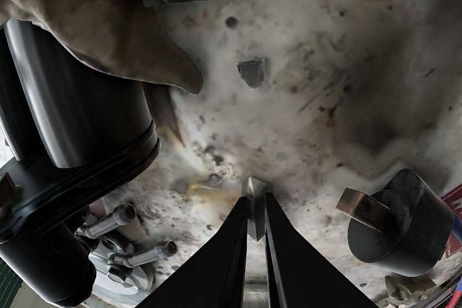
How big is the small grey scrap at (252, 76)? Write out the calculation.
Actual size ≈ 1.0 cm
Endpoints: (250, 60), (254, 89)
Size in the image = √((254 - 250)² + (89 - 60)²) = 29 px
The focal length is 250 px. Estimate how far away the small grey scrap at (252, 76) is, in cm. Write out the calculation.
Depth = focal length × actual size / size in the image = 250 × 1.0 / 29 = 8.6 cm
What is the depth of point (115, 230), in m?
0.134
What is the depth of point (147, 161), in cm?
7.2
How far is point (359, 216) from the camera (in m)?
0.089
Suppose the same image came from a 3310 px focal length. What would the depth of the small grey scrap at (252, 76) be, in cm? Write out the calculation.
Depth = focal length × actual size / size in the image = 3310 × 1.0 / 29 = 114.1 cm
